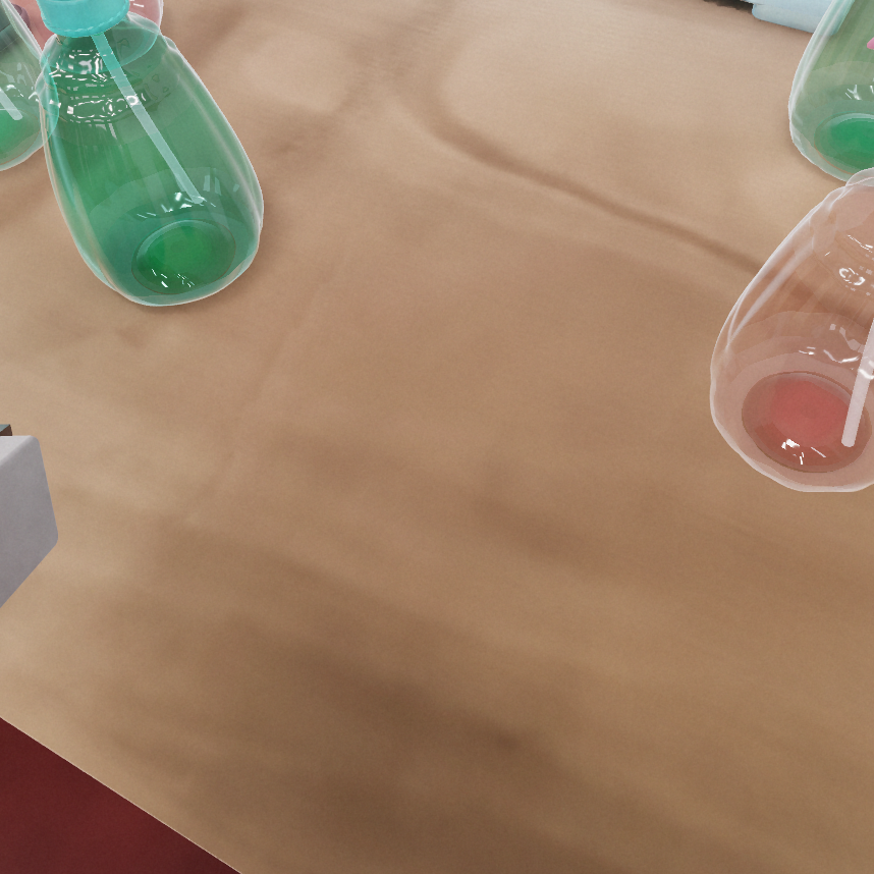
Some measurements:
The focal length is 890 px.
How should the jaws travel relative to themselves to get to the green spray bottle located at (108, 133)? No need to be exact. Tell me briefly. 0.14m to the left, 0.01m up and 0.28m forward, gripper frame.
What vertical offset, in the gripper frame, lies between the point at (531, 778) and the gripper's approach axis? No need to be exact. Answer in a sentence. Go 0.18m down.
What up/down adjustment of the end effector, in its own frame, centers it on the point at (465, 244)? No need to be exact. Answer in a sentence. The TCP, moving up or down in the gripper's own frame to center on the point at (465, 244), needs to go 0.04m down.
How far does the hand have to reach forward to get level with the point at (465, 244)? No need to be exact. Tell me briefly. Approx. 0.36m.
